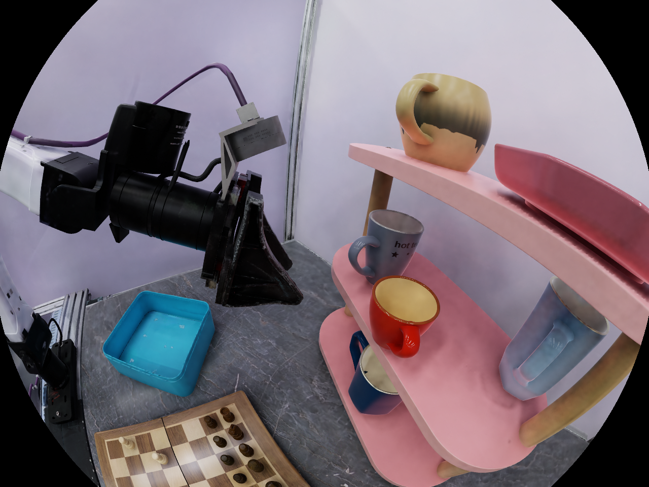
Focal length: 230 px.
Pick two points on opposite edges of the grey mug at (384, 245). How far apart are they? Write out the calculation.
Physical size ≈ 10.1 cm
Endpoints: (366, 278), (404, 213)
Size in the image = √((404 − 366)² + (278 − 213)²) = 75 px
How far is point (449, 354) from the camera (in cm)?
19.8
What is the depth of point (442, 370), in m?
0.181
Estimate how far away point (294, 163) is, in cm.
69.5
